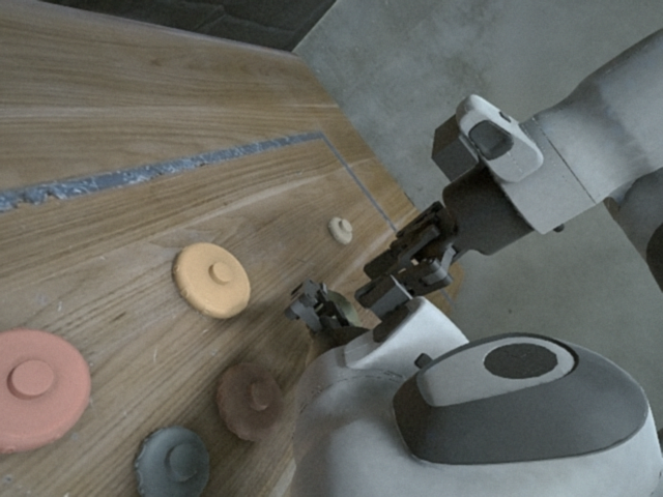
[request] Which is nearer in depth, the yellow orange ring located at x=211, y=264 or the small cream ring located at x=342, y=232?
[reply] the yellow orange ring
[request] Which is nearer in depth, pixel x=172, y=59 or the blue grey ring located at x=155, y=472?
[reply] the blue grey ring located at x=155, y=472
[request] Which is nearer in depth, pixel x=256, y=141 or pixel x=125, y=214?
[reply] pixel x=125, y=214
[request] Which is nearer in depth, pixel x=655, y=478 or pixel x=122, y=240?
[reply] pixel x=655, y=478
